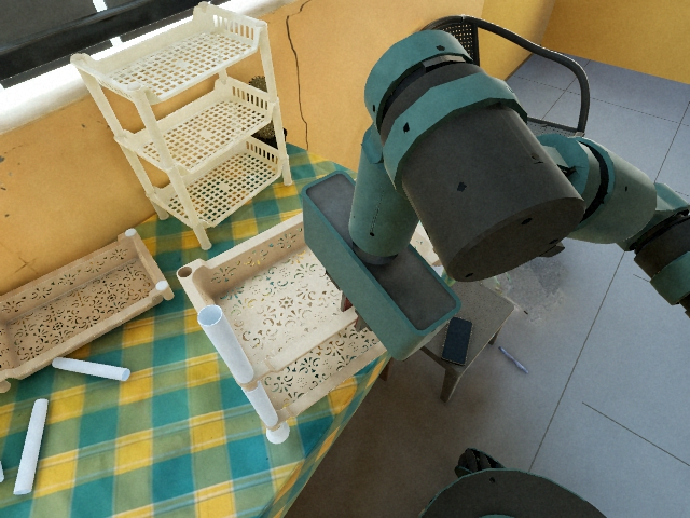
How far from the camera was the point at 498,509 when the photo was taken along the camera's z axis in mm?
791

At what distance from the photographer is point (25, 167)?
1.985 ft

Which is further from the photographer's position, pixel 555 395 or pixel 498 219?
pixel 555 395

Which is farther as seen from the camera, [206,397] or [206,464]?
[206,397]

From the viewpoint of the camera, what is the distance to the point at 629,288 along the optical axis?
1440 millimetres

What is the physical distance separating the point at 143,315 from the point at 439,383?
906 mm

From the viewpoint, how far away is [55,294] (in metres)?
0.691

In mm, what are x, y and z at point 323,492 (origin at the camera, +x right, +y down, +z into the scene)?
(-57, 630, 1058)

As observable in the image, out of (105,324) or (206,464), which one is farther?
(105,324)

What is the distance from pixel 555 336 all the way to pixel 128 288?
128.4cm

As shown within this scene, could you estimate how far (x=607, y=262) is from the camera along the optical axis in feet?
4.976

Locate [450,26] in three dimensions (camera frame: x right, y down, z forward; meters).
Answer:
(0.372, -0.823, 1.389)

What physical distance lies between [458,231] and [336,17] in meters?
1.049

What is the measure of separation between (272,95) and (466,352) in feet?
2.590

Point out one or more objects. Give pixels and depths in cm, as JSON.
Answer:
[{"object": "beige basket rack", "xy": [297, 350], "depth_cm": 39.7}, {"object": "black phone", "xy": [455, 331], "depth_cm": 109.0}, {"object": "white tube", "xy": [220, 340], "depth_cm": 29.8}]

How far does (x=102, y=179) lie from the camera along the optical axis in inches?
27.95

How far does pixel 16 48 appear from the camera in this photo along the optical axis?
57.6 cm

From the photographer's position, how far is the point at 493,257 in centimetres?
14.7
